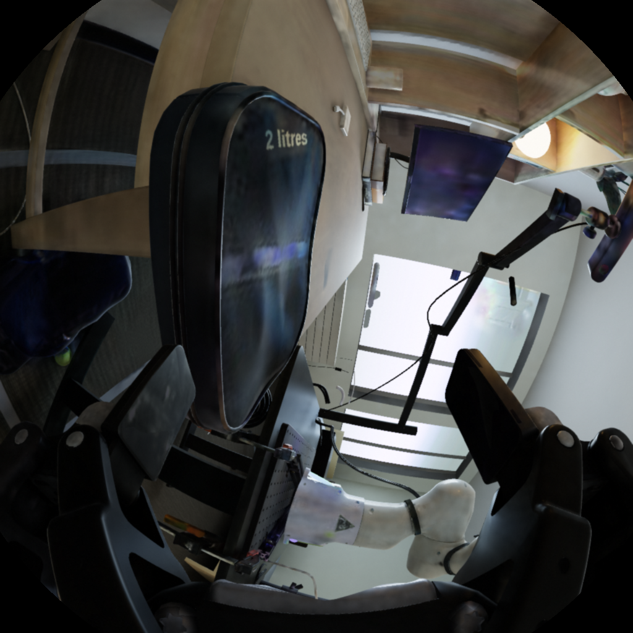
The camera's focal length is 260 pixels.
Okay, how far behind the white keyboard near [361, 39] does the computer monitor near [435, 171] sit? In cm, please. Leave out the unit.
44.0
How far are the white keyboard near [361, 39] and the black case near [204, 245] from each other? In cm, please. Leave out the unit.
61.3
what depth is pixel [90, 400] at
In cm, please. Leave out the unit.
50.0
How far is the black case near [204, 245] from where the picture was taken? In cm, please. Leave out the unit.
10.7
